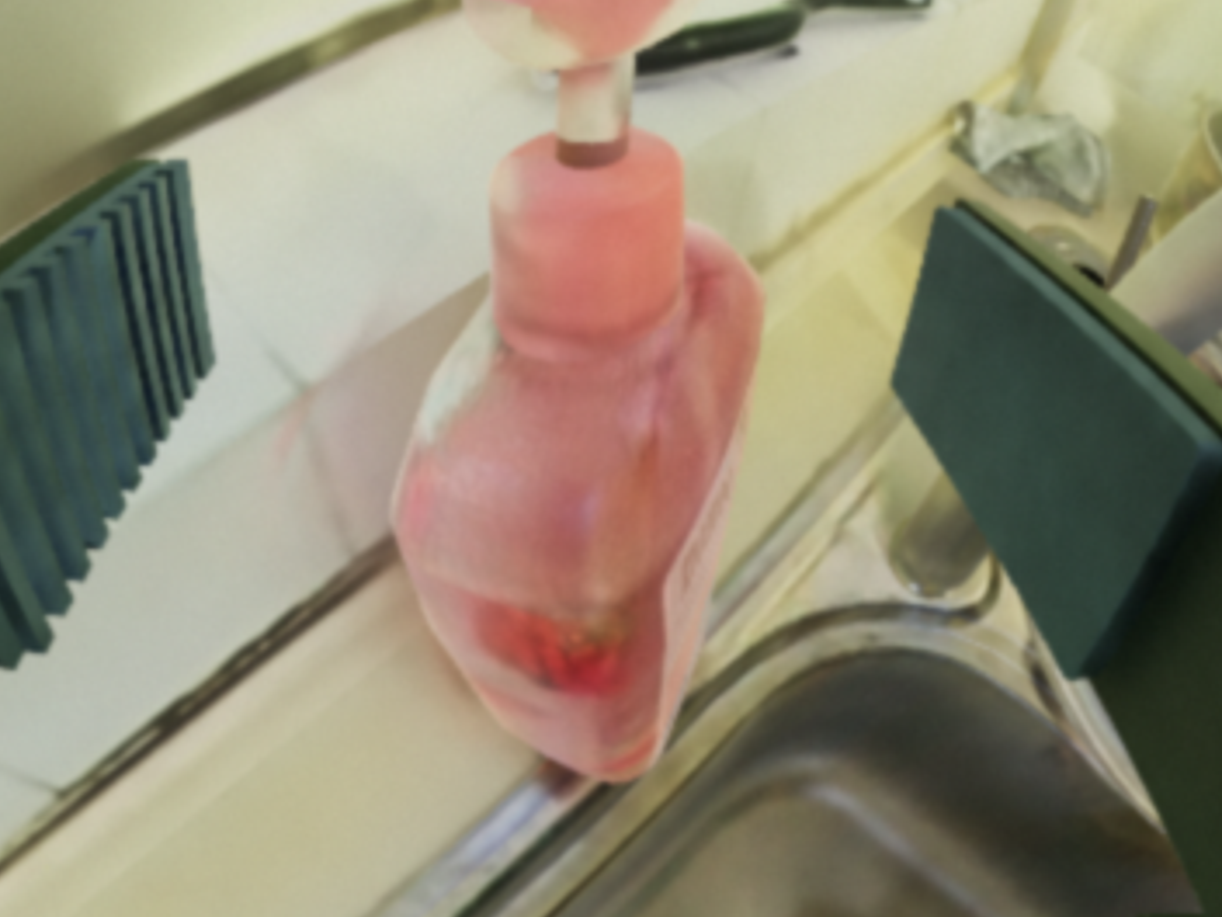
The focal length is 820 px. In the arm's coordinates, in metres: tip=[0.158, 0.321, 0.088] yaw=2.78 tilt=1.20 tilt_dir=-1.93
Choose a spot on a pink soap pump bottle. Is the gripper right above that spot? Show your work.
Pink soap pump bottle: pixel (546, 578)
Where the gripper would land: (537, 591)
Offset right in the image ≈ 0.002 m
Offset up in the image ≈ 0.002 m
Image right, in the arm's axes = (cos(yaw), sin(yaw)) = (cos(2.78), sin(2.78)) = (-0.935, 0.354)
Image up, in the arm's axes = (-sin(yaw), cos(yaw)) = (-0.354, -0.935)
Move = offset right × image right + offset up × image up = 0.002 × (-0.935, 0.354) + 0.002 × (-0.354, -0.935) = (-0.003, -0.001) m
Target = tip + move = (0.158, 0.321) + (-0.003, -0.001) = (0.155, 0.320) m
Length of the move = √((-0.003)² + (-0.001)²) = 0.003 m
Lined up (within 0.02 m)? 0.003 < 0.02, so yes
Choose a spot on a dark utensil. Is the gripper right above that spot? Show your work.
Dark utensil: pixel (716, 36)
Where the gripper would land: (537, 591)
Offset right in the image ≈ 0.061 m
Offset up in the image ≈ 0.215 m
Image right, in the arm's axes = (cos(yaw), sin(yaw)) = (cos(2.78), sin(2.78)) = (-0.935, 0.354)
Image up, in the arm's axes = (-sin(yaw), cos(yaw)) = (-0.354, -0.935)
Move = offset right × image right + offset up × image up = 0.061 × (-0.935, 0.354) + 0.215 × (-0.354, -0.935) = (-0.133, -0.179) m
Target = tip + move = (0.158, 0.321) + (-0.133, -0.179) = (0.025, 0.142) m
Length of the move = √((-0.133)² + (-0.179)²) = 0.223 m
Lined up (within 0.02 m)? 0.223 ≥ 0.02, so no
